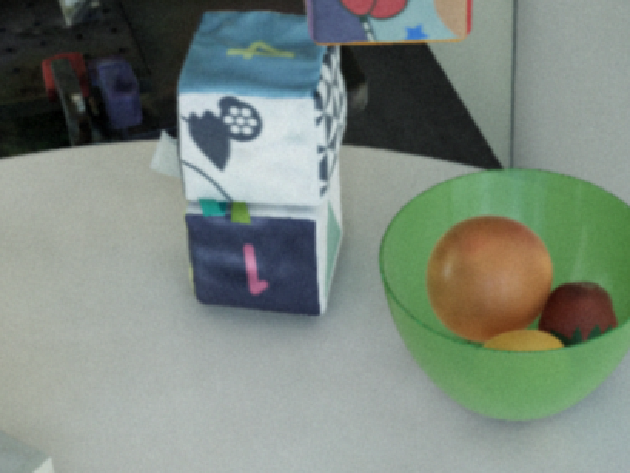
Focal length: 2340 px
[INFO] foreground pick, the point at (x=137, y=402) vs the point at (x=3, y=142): point at (x=137, y=402)
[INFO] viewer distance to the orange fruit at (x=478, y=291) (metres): 1.3
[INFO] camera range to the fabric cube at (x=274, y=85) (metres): 1.3
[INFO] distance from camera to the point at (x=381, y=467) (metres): 1.3
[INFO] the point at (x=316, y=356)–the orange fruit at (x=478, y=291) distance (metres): 0.1
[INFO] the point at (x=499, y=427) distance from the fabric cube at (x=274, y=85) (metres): 0.2
